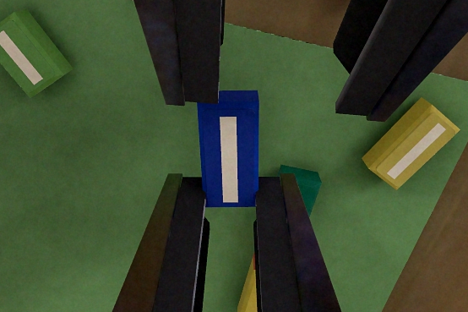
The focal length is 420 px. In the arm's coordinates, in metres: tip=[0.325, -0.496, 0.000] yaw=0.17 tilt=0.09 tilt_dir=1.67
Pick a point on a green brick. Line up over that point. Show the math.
Green brick: pixel (13, 35)
Where the gripper would land: (232, 150)
Offset right in the picture ≈ -0.071 m
Offset up in the picture ≈ 0.046 m
Picture right, in the arm's axes = (cos(yaw), sin(yaw)) = (cos(0.17), sin(0.17)) = (0.986, 0.169)
Picture up, in the arm's axes = (-sin(yaw), cos(yaw)) = (-0.169, 0.986)
Move = offset right × picture right + offset up × picture up = -0.071 × (0.986, 0.169) + 0.046 × (-0.169, 0.986) = (-0.078, 0.033) m
Goal = tip + move = (0.325, -0.496) + (-0.078, 0.033) = (0.247, -0.463) m
Length of the move = √((-0.078)² + 0.033²) = 0.085 m
Lined up to begin with (within 0.02 m)? 0.085 ≥ 0.02, so no
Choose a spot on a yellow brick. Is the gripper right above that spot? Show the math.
Yellow brick: pixel (416, 145)
Where the gripper would land: (232, 150)
Offset right in the picture ≈ 0.068 m
Offset up in the picture ≈ 0.008 m
Picture right, in the arm's axes = (cos(yaw), sin(yaw)) = (cos(0.17), sin(0.17)) = (0.986, 0.169)
Picture up, in the arm's axes = (-sin(yaw), cos(yaw)) = (-0.169, 0.986)
Move = offset right × picture right + offset up × picture up = 0.068 × (0.986, 0.169) + 0.008 × (-0.169, 0.986) = (0.066, 0.019) m
Goal = tip + move = (0.325, -0.496) + (0.066, 0.019) = (0.391, -0.477) m
Length of the move = √(0.066² + 0.019²) = 0.069 m
Lined up (within 0.02 m)? 0.069 ≥ 0.02, so no
